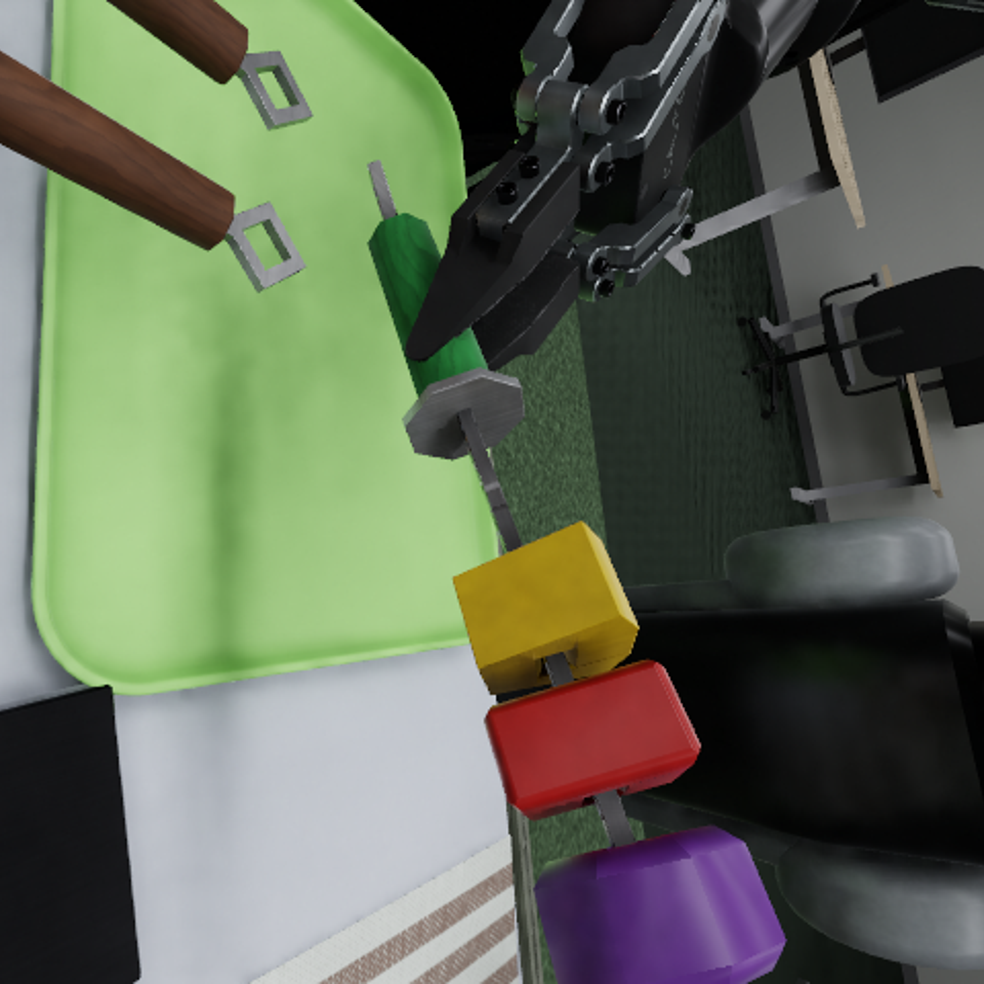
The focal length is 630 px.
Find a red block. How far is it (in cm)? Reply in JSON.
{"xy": [575, 726], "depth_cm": 9.7}
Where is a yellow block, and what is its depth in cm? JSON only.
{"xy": [534, 579], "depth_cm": 11.1}
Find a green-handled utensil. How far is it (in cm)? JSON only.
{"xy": [447, 423], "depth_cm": 14.7}
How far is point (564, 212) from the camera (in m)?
0.156
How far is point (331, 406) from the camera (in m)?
0.320
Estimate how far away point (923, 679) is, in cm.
37.2
